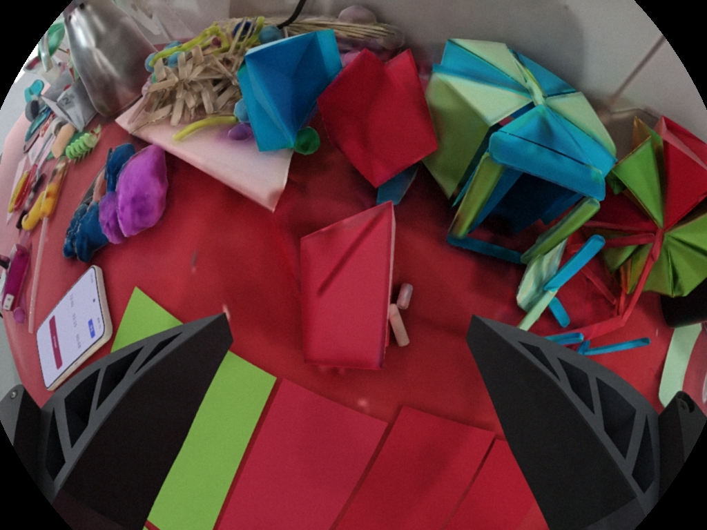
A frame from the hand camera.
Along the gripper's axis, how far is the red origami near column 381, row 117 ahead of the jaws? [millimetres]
roughly 111 mm
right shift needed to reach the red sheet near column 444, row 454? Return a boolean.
true
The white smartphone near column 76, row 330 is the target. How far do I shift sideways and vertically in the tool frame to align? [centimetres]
left: 26.9 cm and down: 6.3 cm
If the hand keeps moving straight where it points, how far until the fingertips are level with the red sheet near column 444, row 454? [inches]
roughly 0.5 in
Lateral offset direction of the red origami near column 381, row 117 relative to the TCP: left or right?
right
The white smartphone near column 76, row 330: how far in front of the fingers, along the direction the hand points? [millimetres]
roughly 49 mm
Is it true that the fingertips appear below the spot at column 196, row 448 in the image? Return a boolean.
false
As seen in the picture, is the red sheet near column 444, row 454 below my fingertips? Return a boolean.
true
